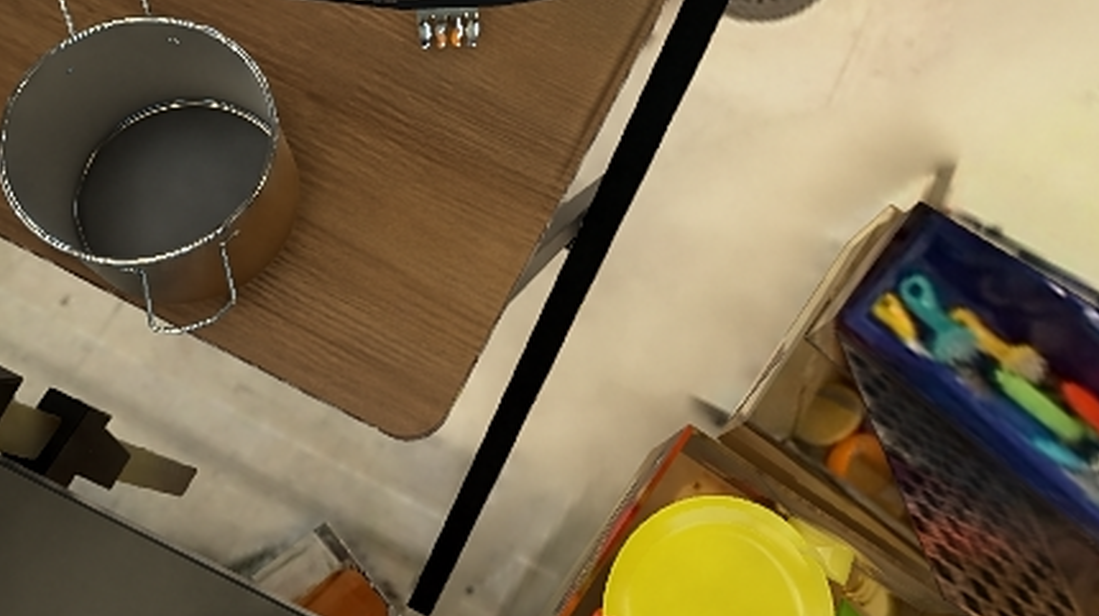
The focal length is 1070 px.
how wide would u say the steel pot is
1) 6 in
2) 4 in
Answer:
2
